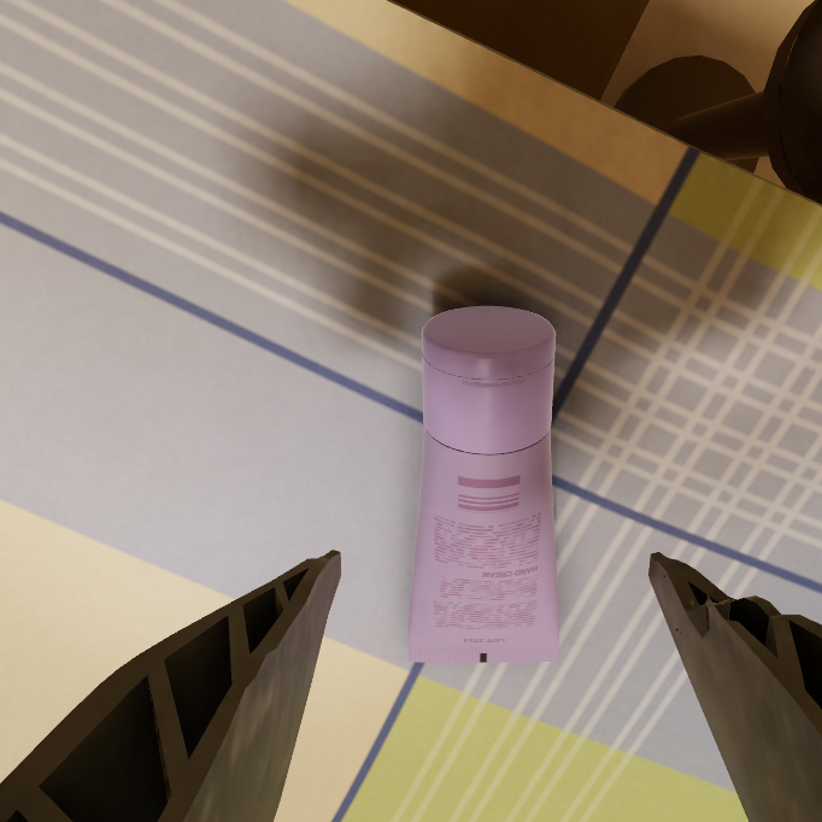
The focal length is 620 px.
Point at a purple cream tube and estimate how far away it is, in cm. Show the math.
Pixel: (511, 558)
Edge pixels: (414, 544), (555, 544)
Apparent span = 555 - 414 = 141 px
Physical span ≈ 3.6 cm
Depth = focal length × physical span / apparent span = 620 × 3.6 / 141 = 15.8 cm
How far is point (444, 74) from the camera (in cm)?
14.2
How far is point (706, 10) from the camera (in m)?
0.788
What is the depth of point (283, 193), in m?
0.149
